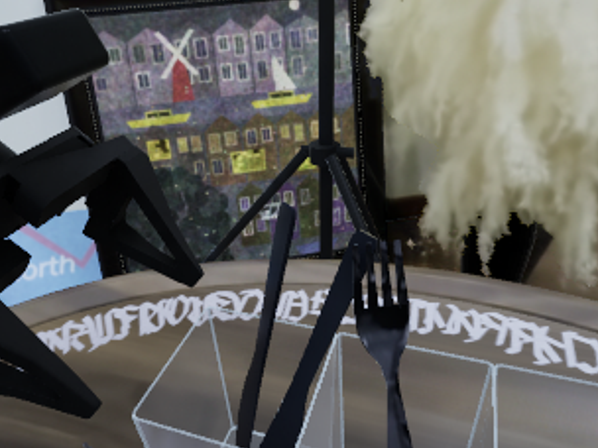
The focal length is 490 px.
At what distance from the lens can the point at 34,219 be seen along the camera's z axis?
218mm

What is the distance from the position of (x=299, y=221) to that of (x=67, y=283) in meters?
0.509

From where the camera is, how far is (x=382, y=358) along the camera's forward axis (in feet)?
0.765

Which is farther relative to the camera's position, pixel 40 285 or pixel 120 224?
pixel 40 285

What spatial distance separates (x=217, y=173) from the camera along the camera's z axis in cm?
96.9

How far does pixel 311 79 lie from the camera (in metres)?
0.952

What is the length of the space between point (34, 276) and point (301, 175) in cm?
59.5

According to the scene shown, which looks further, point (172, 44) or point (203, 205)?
point (203, 205)

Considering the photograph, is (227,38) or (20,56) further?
(227,38)

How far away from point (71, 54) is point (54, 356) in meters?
0.116

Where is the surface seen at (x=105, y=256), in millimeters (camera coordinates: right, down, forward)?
(-380, 63, 947)

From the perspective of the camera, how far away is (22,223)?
26.6 cm

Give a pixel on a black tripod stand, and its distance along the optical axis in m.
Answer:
(357, 211), 0.666 m

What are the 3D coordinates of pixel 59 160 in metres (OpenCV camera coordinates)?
(-0.116, -0.031, 0.233)

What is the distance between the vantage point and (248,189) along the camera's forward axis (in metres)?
0.987

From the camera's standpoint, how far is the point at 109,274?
3.140ft

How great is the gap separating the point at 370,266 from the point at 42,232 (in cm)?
94.1

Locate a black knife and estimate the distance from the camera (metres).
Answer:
(317, 346), 0.245 metres

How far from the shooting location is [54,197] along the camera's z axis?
0.706 feet

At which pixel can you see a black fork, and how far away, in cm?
(388, 329), 23.5 cm
